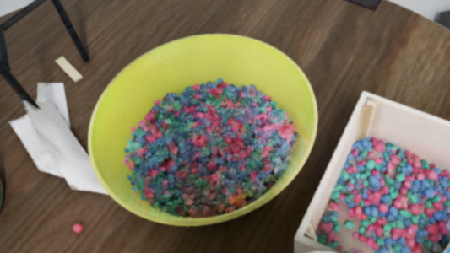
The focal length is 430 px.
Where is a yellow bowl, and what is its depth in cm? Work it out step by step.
Location: (106, 164)
Opposite edges: (92, 166), (313, 92)
Apparent size = √((313 - 92)² + (166 - 92)²) = 233 px
True size ≈ 17.5 cm
Depth = focal length · true size / apparent size = 430 · 17.5 / 233 = 32.3 cm
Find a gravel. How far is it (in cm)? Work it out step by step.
Location: (214, 144)
Opposite edges: (153, 208), (261, 92)
Apparent size = √((261 - 153)² + (208 - 92)²) = 158 px
True size ≈ 13.5 cm
Depth = focal length · true size / apparent size = 430 · 13.5 / 158 = 36.7 cm
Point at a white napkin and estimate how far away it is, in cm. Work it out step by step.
Location: (59, 154)
Opposite edges: (22, 103), (83, 190)
Apparent size = √((83 - 22)² + (190 - 103)²) = 106 px
True size ≈ 8.6 cm
Depth = focal length · true size / apparent size = 430 · 8.6 / 106 = 34.9 cm
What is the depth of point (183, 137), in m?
0.375
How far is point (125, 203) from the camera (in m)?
0.291
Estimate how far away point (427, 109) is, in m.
0.412
